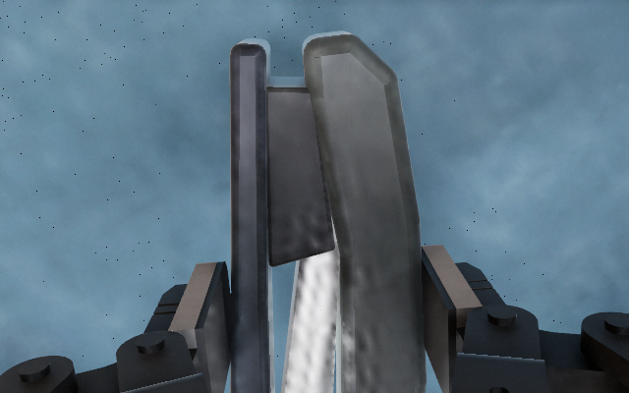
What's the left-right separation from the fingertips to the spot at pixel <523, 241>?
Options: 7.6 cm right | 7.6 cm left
7.6 cm right
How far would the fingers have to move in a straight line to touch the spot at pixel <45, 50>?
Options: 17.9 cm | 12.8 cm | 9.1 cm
12.8 cm
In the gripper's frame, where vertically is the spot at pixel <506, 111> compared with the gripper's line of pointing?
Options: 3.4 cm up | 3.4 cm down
3.4 cm up
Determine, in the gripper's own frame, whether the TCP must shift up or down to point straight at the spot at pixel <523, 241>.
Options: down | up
down
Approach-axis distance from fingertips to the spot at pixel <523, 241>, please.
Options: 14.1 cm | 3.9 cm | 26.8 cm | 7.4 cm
7.4 cm
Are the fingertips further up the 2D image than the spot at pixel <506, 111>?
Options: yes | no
no
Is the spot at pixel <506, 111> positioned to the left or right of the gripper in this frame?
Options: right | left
right
